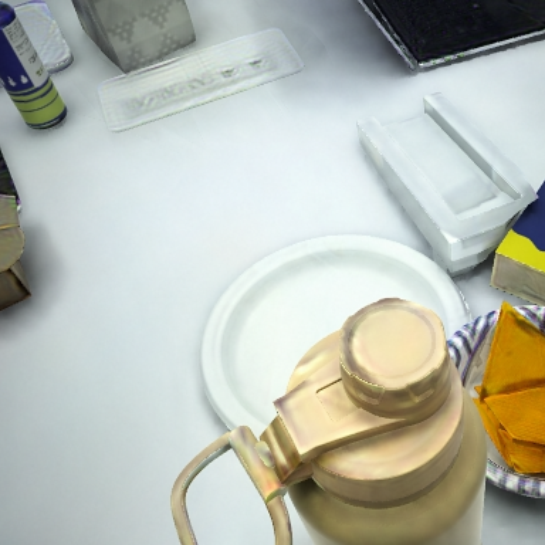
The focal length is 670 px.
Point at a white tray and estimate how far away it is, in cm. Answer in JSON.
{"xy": [435, 171], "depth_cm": 64.4}
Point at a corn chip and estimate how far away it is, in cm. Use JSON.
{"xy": [532, 460], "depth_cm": 45.4}
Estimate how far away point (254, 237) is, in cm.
64.9
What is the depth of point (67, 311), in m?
0.614
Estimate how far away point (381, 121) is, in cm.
74.3
